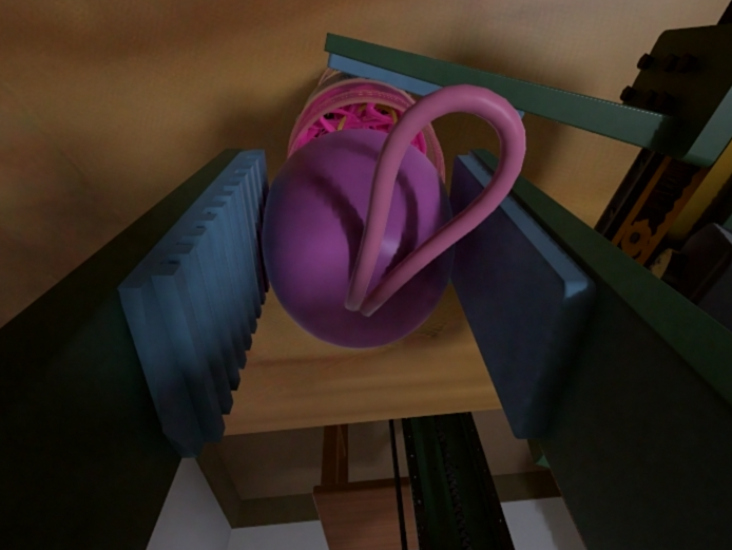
### Please report the distance between the lens and the plastic bottle seen at (344,86).
A) 4.4 cm
B) 8.2 cm
C) 1.2 cm
D) 2.3 cm
B) 8.2 cm

### Camera distance of the purple bottle cap seen at (362,268)?
A) 5.1 cm
B) 9.0 cm
C) 1.7 cm
D) 2.9 cm
A) 5.1 cm

### the point at (389,151) vs the point at (672,81), which is further away
A) the point at (389,151)
B) the point at (672,81)
B) the point at (672,81)

### Which of these is closer to the viewer: the point at (428,545) or the point at (129,510)?
A) the point at (428,545)
B) the point at (129,510)
B) the point at (129,510)

### Is distance camera to the point at (717,311) smaller than 9.9 cm?
A) No
B) Yes
B) Yes

